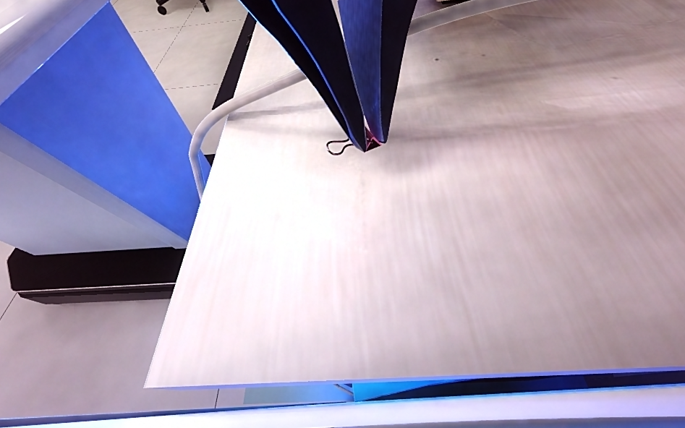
- Need to know the nearer one: the surface at <540, 345> or the surface at <3, 333>.
- the surface at <540, 345>
- Which of the surface at <362, 64> and the surface at <614, 420> is at the greater distance from the camera?
- the surface at <614, 420>
- What is the depth value of the surface at <92, 249>?
- 88.2 centimetres
